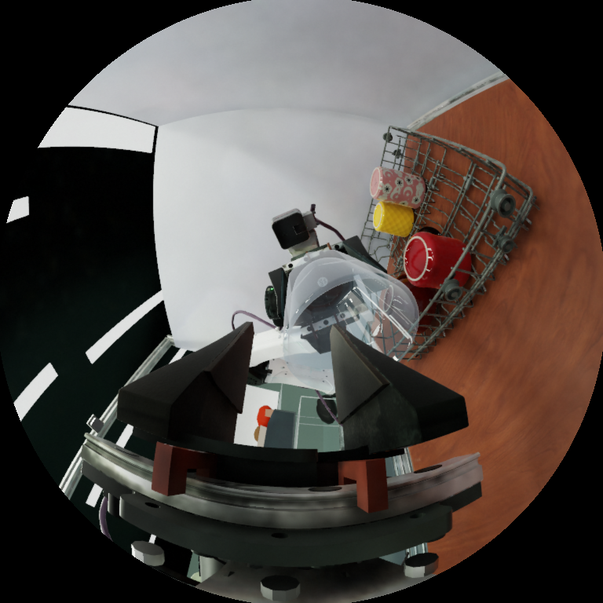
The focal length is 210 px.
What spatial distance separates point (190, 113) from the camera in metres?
0.455

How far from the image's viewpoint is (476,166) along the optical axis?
20.6 cm

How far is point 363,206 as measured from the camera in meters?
0.638

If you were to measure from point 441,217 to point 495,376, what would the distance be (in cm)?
31.8

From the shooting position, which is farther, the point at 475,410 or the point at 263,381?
the point at 263,381

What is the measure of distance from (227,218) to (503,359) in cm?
81.4

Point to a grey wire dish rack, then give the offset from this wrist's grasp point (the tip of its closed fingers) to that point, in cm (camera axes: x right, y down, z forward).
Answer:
(497, 201), offset (18.3, -10.4, -1.7)

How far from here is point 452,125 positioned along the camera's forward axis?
24.1cm

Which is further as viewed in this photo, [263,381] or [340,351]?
[263,381]

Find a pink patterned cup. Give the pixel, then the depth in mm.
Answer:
[385, 179], 383 mm

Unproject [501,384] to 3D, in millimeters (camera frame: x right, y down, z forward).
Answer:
(254, 105, 166)

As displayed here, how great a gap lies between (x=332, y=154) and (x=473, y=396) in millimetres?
727

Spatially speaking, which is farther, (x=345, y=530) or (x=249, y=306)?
(x=249, y=306)

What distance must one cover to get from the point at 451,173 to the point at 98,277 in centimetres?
218.4

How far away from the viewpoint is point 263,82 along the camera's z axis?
12.90 inches

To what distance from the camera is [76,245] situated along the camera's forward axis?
880 mm

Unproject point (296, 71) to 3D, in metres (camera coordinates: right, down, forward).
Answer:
(-0.012, -0.534, 0.278)

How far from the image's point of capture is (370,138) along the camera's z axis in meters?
0.526

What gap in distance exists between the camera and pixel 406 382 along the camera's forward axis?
0.169 feet
